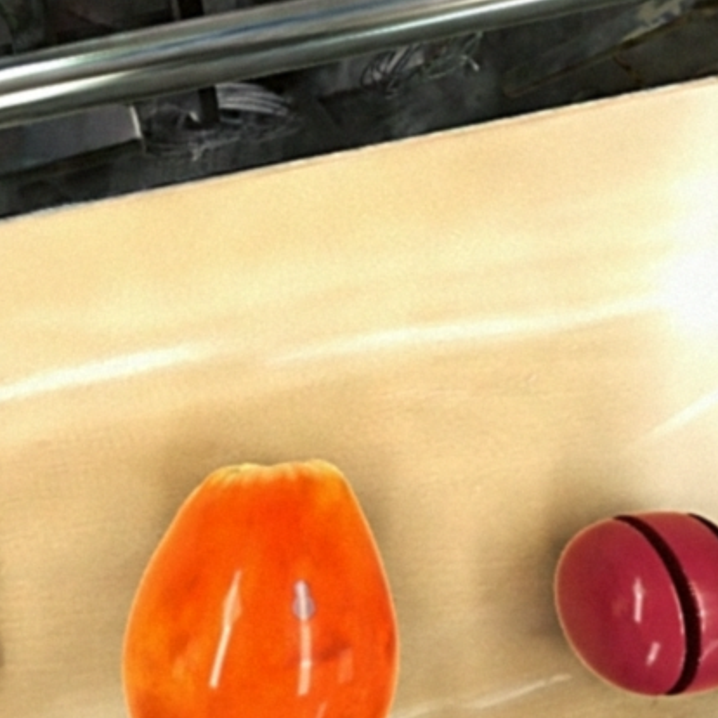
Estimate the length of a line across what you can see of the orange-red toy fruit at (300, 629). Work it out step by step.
Physical size: about 7.2 cm
Endpoints: (124, 639), (396, 625)
Size in the image = sqrt((396 - 124)^2 + (639 - 625)^2) = 272 px
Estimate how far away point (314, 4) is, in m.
0.285
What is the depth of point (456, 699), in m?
0.260
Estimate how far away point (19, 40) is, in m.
0.458
